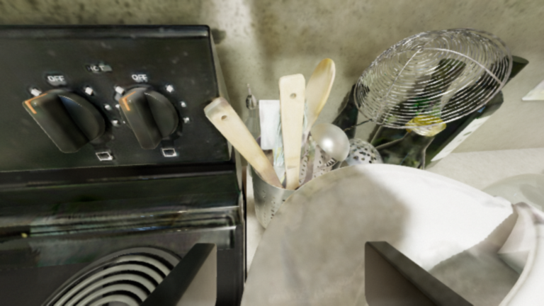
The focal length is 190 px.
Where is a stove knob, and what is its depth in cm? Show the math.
Location: (151, 113)
Edges: (129, 127), (169, 100)
Apparent size = √((169 - 129)² + (127 - 100)²) = 48 px
Physical size ≈ 5.0 cm
Depth = focal length · physical size / apparent size = 190 · 5.0 / 48 = 19.8 cm
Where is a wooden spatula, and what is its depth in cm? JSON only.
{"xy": [287, 102], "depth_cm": 20.3}
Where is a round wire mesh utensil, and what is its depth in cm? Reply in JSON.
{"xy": [432, 32], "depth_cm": 21.0}
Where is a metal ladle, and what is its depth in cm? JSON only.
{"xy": [325, 140], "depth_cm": 21.7}
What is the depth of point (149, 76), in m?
0.178
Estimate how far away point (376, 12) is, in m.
0.254
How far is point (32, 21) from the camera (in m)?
0.228
